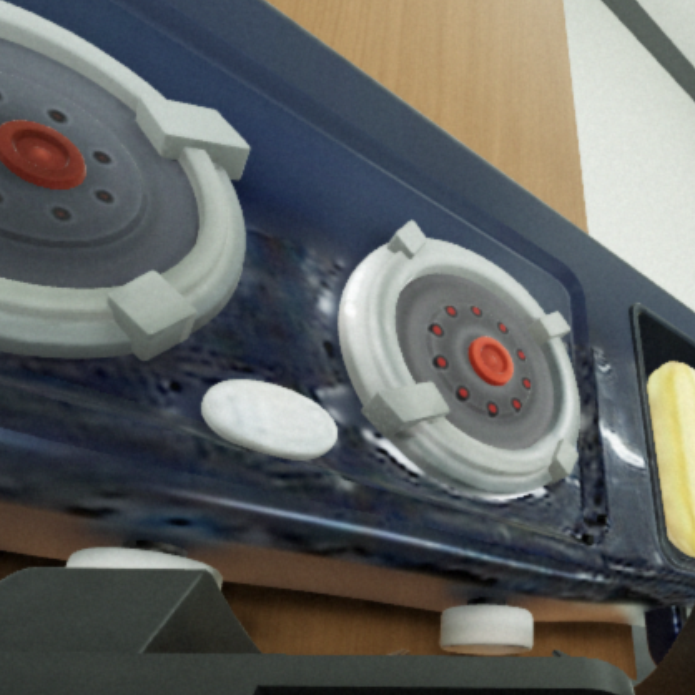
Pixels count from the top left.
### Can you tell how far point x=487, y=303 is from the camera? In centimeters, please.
17.8 cm, roughly.

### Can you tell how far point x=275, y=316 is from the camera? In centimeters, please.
14.7 cm, roughly.

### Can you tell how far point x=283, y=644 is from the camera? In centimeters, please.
14.2 cm, roughly.

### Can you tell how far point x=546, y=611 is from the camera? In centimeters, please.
15.1 cm, roughly.

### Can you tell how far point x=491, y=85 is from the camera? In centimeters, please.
34.8 cm, roughly.

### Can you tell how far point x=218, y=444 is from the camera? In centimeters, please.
11.9 cm, roughly.

